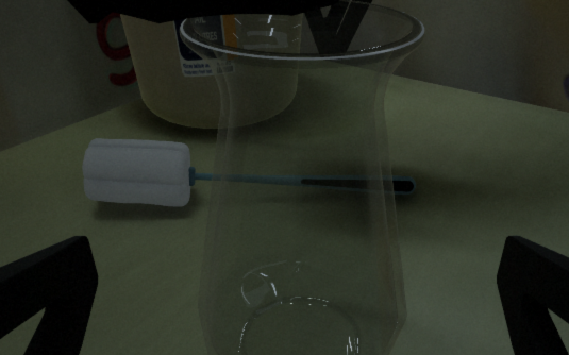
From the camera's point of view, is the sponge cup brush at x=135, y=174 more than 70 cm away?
No
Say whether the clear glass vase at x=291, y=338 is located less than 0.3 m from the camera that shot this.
Yes
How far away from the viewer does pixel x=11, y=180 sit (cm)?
Around 45.6 cm
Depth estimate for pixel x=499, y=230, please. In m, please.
Around 0.383 m
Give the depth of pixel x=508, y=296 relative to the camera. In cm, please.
Around 12.1 cm
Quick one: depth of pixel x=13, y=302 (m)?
Around 0.096 m
